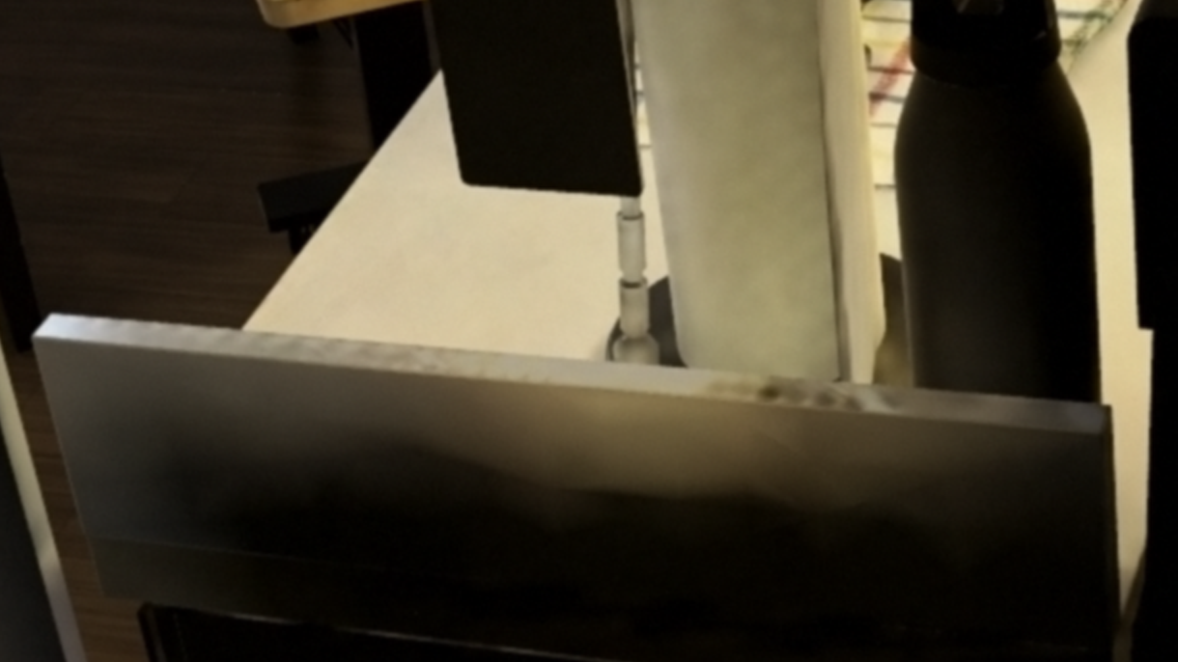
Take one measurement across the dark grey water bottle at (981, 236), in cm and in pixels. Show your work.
Real span ≈ 8.0 cm
Edges: (900, 240), (1094, 231)
Span in the image = √((1094 − 900)² + (240 − 231)²) = 194 px
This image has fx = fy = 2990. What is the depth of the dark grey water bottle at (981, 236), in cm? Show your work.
Depth = focal length × real span / span in the image = 2990 × 8.0 / 194 = 123.3 cm
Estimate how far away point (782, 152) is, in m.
1.328
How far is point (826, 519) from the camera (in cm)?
125.0
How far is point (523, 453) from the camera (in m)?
1.284
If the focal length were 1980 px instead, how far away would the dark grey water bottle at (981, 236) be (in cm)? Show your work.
Depth = focal length × real span / span in the image = 1980 × 8.0 / 194 = 81.6 cm
